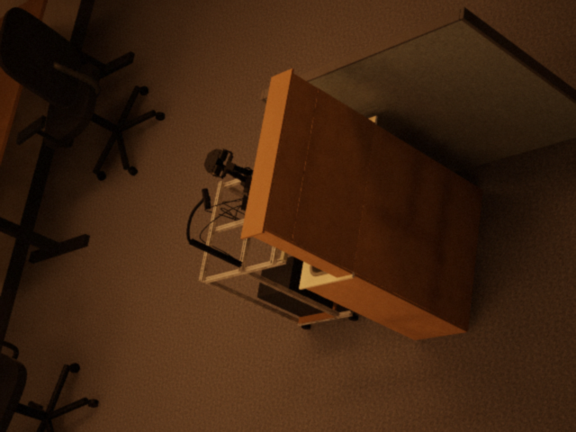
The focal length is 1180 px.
Based on this photo, what's the distance between the spot at (x=238, y=290) and the spot at (x=551, y=382)? In the real scene, the spot at (x=238, y=290) and the spot at (x=551, y=382) are separated by 2.03 m, point to point.
Tell me the distance from the viewpoint to the spot at (x=296, y=423). From the viewpoint of this photo, the spot at (x=296, y=423) is 5.11 m away.
distance camera the spot at (x=551, y=382) From the lens, the spot at (x=551, y=382) is about 4.18 m away.
Is the spot at (x=524, y=343) or the spot at (x=238, y=290) the nearer one? Comparing the spot at (x=524, y=343) with the spot at (x=238, y=290), the nearer to the camera is the spot at (x=524, y=343).
What is the true 3D distance from the spot at (x=341, y=392) to the spot at (x=560, y=360)? The 3D distance between the spot at (x=341, y=392) and the spot at (x=560, y=360) comes to 1.10 m.
The spot at (x=543, y=313) — depth? The spot at (x=543, y=313) sits 4.32 m from the camera.
If you measured from the camera, how much farther would the spot at (x=341, y=392) be than the spot at (x=560, y=360)? The additional distance from the camera to the spot at (x=341, y=392), beyond the spot at (x=560, y=360), is 0.78 m.
